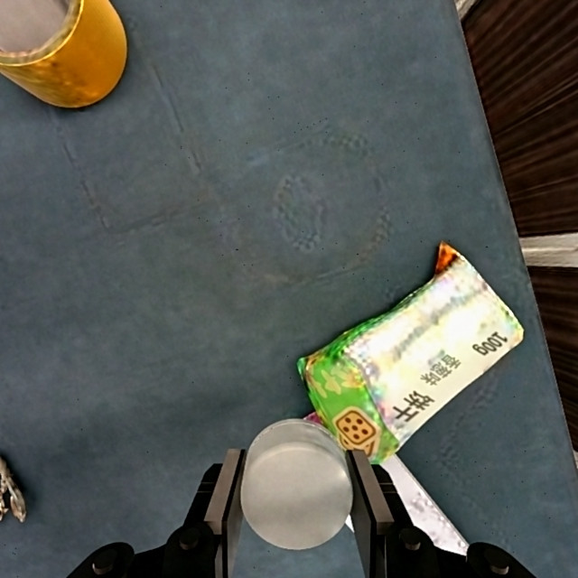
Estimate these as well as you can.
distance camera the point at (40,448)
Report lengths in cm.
26.7
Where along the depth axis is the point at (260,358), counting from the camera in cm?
26.6
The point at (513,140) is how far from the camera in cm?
70.0
